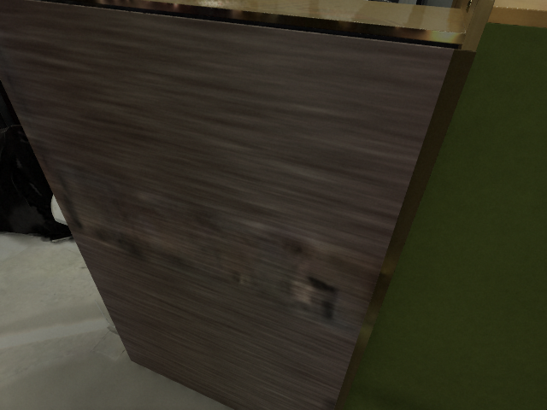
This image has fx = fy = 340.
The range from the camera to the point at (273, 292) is 567 millimeters.
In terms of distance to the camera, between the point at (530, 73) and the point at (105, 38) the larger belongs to the point at (105, 38).
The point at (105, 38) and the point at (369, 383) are 686 millimeters apart.
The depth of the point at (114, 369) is 1031 millimeters.
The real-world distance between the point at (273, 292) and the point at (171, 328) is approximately 370 millimeters.
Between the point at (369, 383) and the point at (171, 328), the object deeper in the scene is the point at (171, 328).
